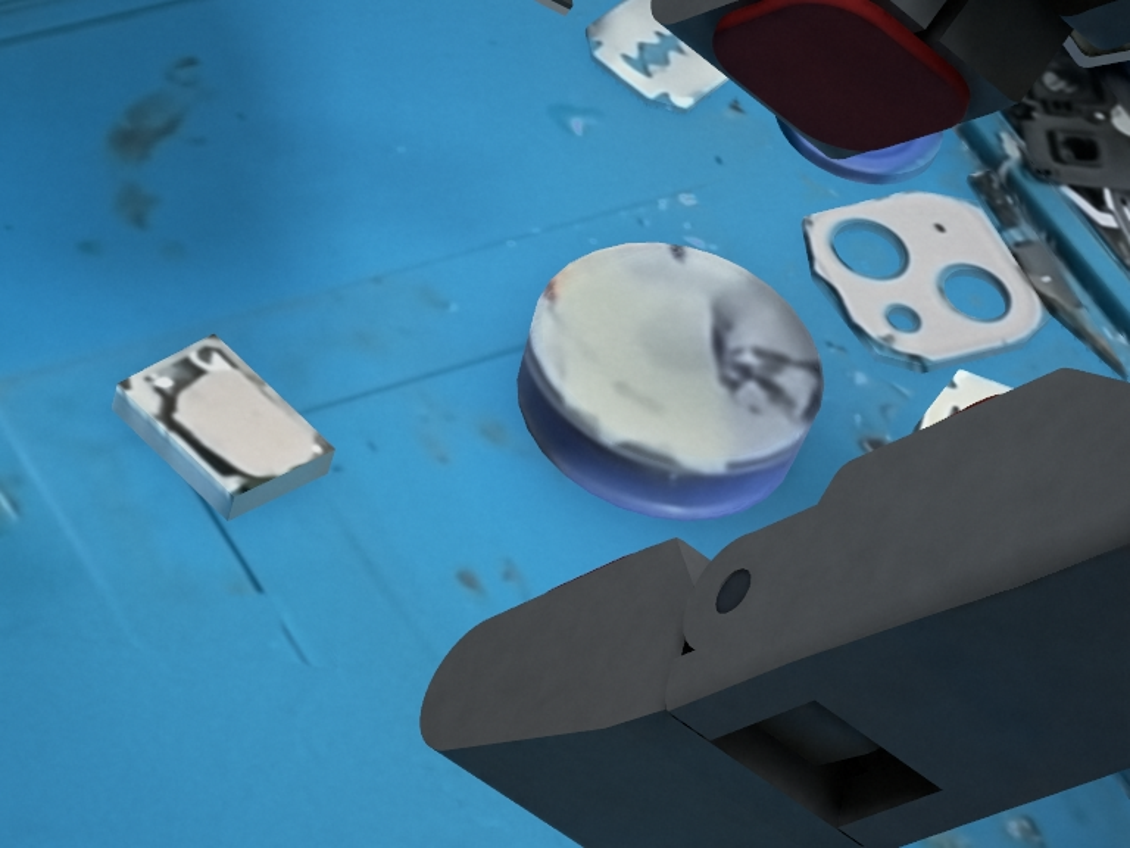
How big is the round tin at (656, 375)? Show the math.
Physical span ≈ 4.6 cm
Opposite edges: (534, 314), (800, 447)
Apparent span = sqrt((800 - 534)^2 + (447 - 314)^2) = 297 px
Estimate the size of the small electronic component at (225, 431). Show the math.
Physical span ≈ 2.9 cm
Opposite edges: (154, 364), (288, 491)
Apparent span = sqrt((288 - 154)^2 + (491 - 364)^2) = 185 px
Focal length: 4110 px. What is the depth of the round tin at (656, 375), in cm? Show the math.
Distance from the camera = focal length * physical span / apparent span = 4110 * 4.6 / 297 = 63.7 cm
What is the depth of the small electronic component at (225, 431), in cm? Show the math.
Distance from the camera = focal length * physical span / apparent span = 4110 * 2.9 / 185 = 64.4 cm
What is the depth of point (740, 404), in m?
0.635
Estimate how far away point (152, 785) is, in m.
0.578
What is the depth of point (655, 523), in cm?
63.4
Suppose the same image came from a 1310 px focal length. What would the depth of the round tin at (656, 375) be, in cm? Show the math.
Distance from the camera = focal length * physical span / apparent span = 1310 * 4.6 / 297 = 20.3 cm
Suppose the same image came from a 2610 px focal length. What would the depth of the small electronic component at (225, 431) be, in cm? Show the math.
Distance from the camera = focal length * physical span / apparent span = 2610 * 2.9 / 185 = 40.9 cm
